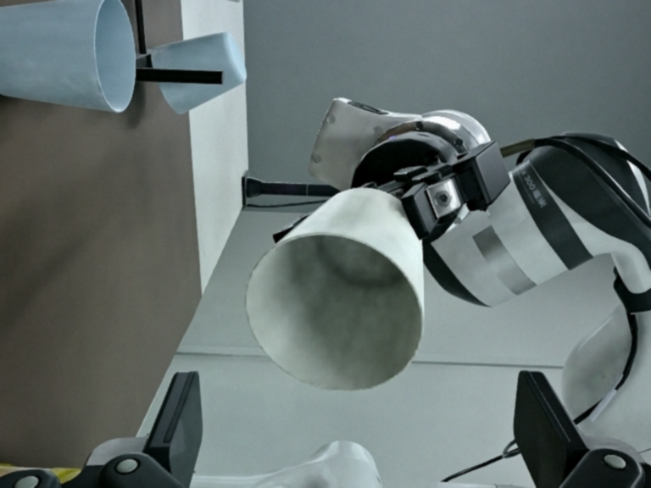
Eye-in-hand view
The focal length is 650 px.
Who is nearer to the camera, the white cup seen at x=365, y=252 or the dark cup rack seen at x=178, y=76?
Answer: the white cup
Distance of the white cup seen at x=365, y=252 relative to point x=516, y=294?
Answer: roughly 258 mm
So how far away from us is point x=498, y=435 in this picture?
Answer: roughly 1681 mm
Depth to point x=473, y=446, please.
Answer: roughly 1641 mm
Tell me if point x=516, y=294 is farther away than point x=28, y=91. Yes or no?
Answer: yes
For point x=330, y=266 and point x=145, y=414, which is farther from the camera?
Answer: point x=145, y=414
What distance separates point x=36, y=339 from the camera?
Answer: roughly 515 mm
